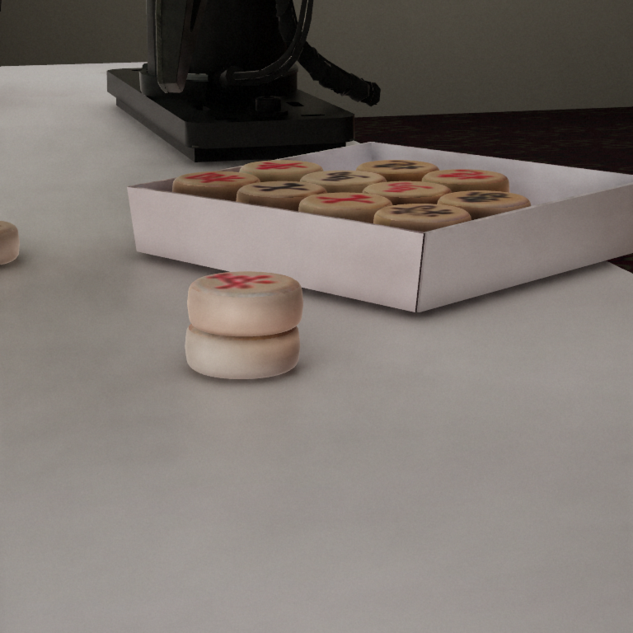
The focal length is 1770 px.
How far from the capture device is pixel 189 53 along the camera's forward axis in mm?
449

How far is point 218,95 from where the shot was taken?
0.755 metres

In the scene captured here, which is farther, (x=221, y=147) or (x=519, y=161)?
(x=221, y=147)

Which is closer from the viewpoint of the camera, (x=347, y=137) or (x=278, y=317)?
(x=278, y=317)

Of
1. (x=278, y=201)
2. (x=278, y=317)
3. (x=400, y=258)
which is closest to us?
(x=278, y=317)

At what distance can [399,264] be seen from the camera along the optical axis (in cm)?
45.7

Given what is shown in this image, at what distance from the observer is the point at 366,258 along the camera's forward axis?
0.465m

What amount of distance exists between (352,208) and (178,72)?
0.227 ft

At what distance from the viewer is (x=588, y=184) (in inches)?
21.41

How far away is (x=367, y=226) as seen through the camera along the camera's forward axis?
46.3cm

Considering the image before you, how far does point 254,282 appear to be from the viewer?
1.337 ft

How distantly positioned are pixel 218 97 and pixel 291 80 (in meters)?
0.036

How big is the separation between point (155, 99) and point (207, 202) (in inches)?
10.35

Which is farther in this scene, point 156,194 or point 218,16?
point 218,16

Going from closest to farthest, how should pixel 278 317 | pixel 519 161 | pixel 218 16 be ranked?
pixel 278 317 → pixel 519 161 → pixel 218 16

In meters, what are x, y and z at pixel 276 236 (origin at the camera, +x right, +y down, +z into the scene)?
(-0.011, -0.022, 0.487)

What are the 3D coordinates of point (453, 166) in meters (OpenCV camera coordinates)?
(0.045, -0.049, 0.578)

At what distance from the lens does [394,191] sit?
1.654ft

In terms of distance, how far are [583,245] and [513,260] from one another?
0.112 ft

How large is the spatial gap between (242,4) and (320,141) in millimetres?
86

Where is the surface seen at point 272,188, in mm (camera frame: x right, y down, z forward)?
(-13, -37, 509)

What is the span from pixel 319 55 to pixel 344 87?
0.68 inches

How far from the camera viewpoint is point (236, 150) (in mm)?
702
